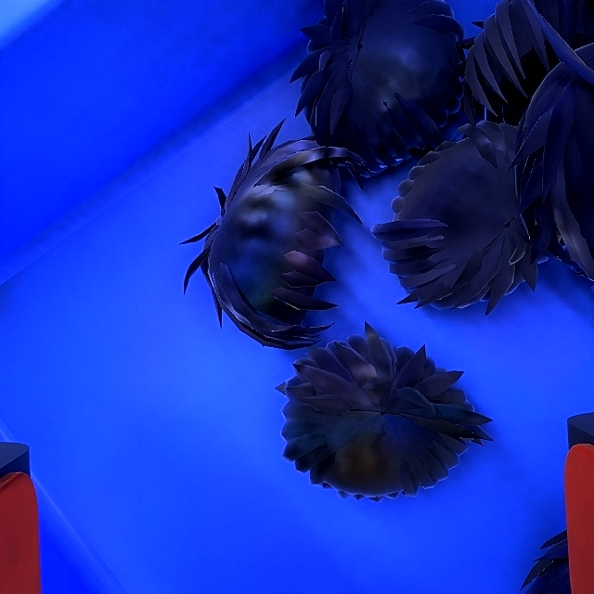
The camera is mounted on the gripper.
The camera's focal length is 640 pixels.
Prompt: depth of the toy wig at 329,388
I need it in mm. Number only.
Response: 176

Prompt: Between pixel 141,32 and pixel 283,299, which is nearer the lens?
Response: pixel 141,32

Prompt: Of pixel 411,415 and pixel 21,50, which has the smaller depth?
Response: pixel 21,50

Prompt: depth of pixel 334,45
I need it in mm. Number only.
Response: 170

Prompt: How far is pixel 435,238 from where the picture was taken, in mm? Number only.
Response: 173

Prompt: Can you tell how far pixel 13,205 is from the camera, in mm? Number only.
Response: 192

